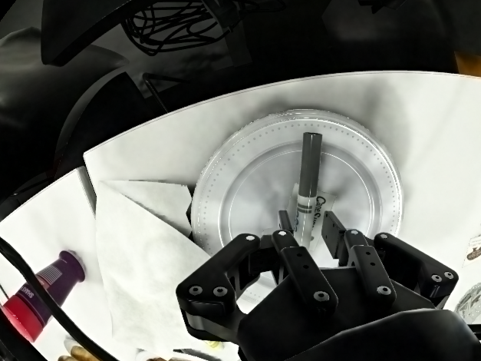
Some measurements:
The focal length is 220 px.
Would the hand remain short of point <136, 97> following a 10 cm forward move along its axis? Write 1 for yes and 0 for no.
1
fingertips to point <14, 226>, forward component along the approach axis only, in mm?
around 14 mm
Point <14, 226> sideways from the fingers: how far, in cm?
left by 42.9 cm
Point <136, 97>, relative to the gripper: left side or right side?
left
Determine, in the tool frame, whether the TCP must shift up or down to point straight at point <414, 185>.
up
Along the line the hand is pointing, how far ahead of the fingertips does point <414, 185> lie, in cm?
around 1.6 cm
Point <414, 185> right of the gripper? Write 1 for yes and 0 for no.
1
